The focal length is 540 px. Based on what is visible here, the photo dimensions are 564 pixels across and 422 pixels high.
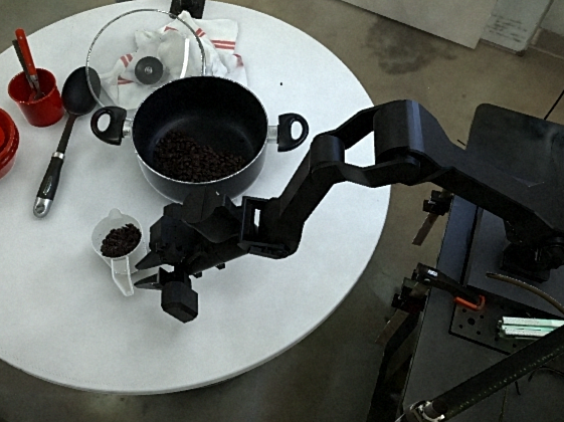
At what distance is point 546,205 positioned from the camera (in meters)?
0.668

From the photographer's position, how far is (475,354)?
30.33 inches

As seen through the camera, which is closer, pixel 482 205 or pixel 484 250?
pixel 482 205

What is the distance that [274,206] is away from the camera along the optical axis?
0.725m

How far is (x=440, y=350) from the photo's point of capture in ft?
2.530

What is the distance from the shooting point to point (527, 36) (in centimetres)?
220.0

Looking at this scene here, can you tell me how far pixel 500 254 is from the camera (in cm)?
80.7

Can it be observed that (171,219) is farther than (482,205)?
Yes

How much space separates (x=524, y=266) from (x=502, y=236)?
67 millimetres

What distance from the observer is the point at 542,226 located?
0.659 m

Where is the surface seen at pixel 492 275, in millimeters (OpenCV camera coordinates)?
(157, 48, 407)

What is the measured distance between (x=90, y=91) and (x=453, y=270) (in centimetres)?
77.3

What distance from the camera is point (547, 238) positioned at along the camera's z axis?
67.5 cm

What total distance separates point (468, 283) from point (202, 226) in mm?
388

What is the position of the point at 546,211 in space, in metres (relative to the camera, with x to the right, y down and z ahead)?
(0.321, 0.001, 0.662)

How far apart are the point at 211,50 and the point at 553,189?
72.7 cm

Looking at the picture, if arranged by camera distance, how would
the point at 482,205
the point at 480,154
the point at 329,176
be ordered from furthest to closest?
1. the point at 480,154
2. the point at 482,205
3. the point at 329,176
